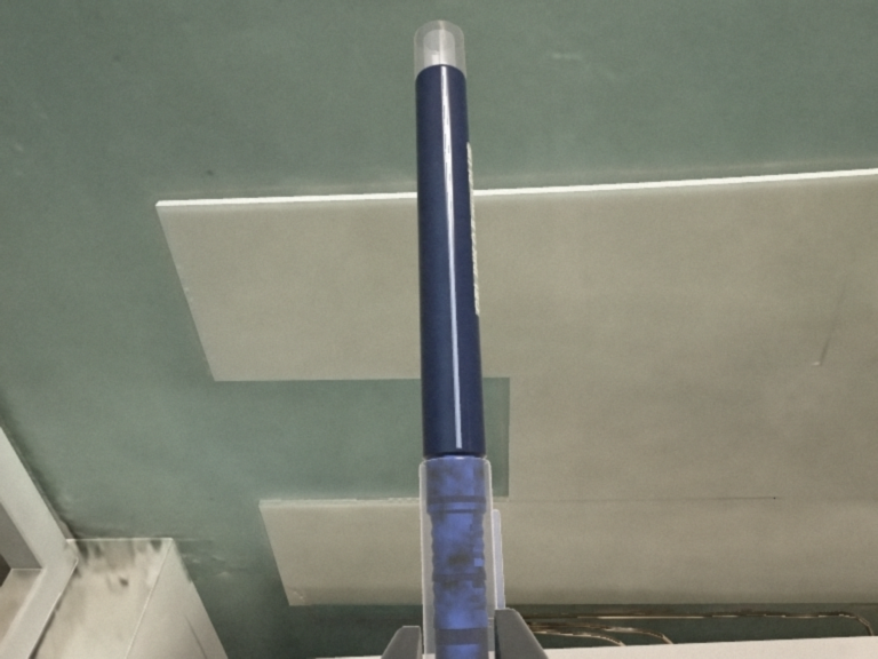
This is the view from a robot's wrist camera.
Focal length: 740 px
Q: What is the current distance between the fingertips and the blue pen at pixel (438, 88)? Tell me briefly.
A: The blue pen at pixel (438, 88) sits 9.4 cm from the gripper's fingertips.
